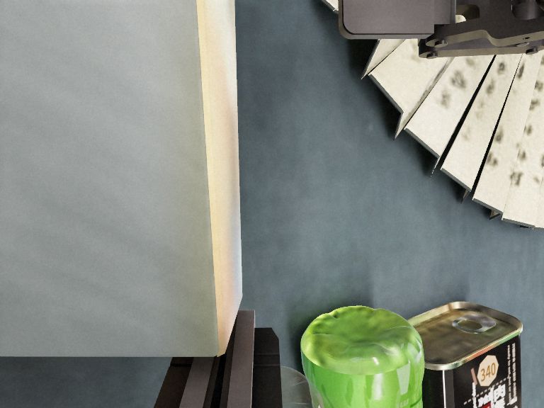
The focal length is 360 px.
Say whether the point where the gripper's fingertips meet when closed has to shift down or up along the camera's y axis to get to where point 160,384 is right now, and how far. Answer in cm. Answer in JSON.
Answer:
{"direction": "down", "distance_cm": 5.4}

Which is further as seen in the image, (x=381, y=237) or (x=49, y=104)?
(x=381, y=237)

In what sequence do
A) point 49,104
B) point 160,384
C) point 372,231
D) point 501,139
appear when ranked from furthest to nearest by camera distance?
1. point 501,139
2. point 372,231
3. point 160,384
4. point 49,104

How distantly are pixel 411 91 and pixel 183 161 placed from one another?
0.632ft

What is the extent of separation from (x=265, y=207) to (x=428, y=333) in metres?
0.155

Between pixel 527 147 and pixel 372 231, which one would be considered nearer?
pixel 372 231

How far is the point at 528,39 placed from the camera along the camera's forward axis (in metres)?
0.141

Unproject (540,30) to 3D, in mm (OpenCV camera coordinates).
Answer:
(97, -63, 132)

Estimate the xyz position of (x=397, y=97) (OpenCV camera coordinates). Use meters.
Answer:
(0.077, -0.065, 0.223)

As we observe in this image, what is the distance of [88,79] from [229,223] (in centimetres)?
4.5

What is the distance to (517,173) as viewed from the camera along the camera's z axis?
0.960ft

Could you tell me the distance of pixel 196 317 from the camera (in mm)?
81

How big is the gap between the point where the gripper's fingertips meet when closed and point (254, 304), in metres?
0.110

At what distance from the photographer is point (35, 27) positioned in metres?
0.075

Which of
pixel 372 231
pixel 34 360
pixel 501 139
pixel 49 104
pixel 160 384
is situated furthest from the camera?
pixel 501 139

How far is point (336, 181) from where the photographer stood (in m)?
0.238

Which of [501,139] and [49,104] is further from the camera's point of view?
[501,139]

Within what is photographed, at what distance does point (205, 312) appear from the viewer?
8.1 cm

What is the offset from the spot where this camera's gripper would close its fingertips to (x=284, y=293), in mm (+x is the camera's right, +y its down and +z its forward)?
(20, 12, 118)

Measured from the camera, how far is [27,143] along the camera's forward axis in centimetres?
7.8

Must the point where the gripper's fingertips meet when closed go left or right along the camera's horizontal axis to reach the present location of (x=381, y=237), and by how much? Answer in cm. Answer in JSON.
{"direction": "right", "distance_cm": 9.0}

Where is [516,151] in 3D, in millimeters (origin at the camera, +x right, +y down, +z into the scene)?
(190, -40, 283)

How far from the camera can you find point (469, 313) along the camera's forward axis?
0.931 ft

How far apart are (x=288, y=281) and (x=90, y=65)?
177 mm

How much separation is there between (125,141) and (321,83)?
0.570 feet

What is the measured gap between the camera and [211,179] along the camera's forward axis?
3.12 inches

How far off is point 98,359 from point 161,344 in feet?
0.417
